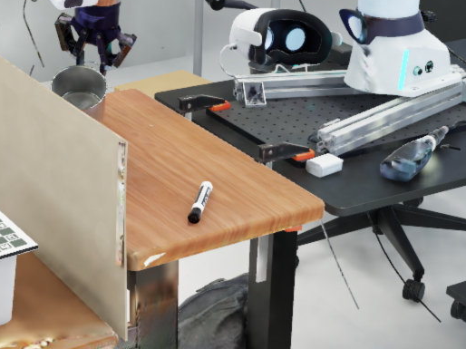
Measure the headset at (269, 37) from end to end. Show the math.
True span ≈ 21.9 cm
Opposite edges: (229, 37), (341, 37)
Apparent span = 341 − 229 = 112 px
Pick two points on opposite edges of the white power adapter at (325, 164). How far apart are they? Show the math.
True span ≈ 6.8 cm
Opposite edges: (307, 171), (343, 158)
Apparent span = √((343 − 307)² + (171 − 158)²) = 38 px
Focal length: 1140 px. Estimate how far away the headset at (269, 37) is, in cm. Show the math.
Distance from the camera = focal length × true span ÷ apparent span = 1140 × 21.9 ÷ 112 = 222.9 cm
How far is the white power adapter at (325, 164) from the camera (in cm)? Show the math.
Distance from the camera = focal length × true span ÷ apparent span = 1140 × 6.8 ÷ 38 = 204.0 cm
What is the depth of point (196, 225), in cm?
166.7
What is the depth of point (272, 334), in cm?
217.6
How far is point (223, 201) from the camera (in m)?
1.74
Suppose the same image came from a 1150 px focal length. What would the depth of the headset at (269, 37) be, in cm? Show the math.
Distance from the camera = focal length × true span ÷ apparent span = 1150 × 21.9 ÷ 112 = 224.9 cm
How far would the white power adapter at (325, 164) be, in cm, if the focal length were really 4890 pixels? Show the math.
Distance from the camera = focal length × true span ÷ apparent span = 4890 × 6.8 ÷ 38 = 875.1 cm
